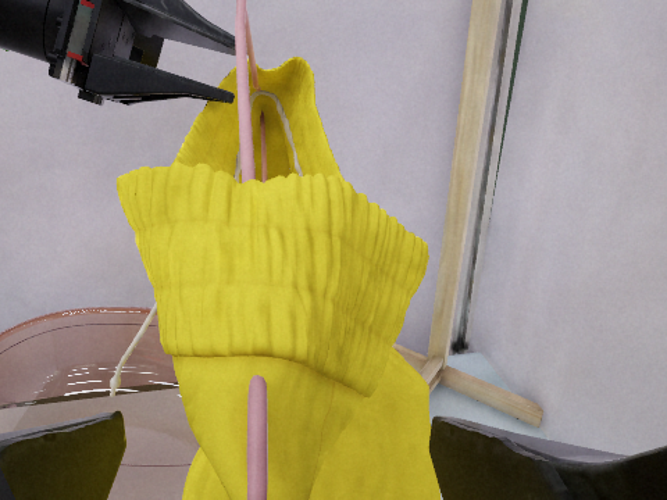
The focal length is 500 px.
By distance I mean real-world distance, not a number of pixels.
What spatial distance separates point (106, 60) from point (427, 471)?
1.001 ft

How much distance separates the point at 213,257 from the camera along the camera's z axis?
121mm

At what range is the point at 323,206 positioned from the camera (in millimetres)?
132

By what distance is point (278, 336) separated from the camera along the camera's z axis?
0.353ft

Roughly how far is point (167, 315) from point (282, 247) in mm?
34

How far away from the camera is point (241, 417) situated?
3.93 inches

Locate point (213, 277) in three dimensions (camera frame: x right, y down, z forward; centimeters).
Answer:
(-2.9, 0.7, 11.8)

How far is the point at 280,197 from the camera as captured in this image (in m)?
0.132

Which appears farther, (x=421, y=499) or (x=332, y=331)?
(x=421, y=499)

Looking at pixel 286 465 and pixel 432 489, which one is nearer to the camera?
pixel 286 465

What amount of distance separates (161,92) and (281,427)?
22.7cm

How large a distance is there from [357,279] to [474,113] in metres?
0.431

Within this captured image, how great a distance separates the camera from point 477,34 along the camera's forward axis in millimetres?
490

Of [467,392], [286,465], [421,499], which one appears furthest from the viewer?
[467,392]

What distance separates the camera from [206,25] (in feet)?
0.887

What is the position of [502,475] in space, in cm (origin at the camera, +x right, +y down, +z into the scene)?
(3.1, 4.1, 9.3)

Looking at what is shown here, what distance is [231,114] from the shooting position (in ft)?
1.090
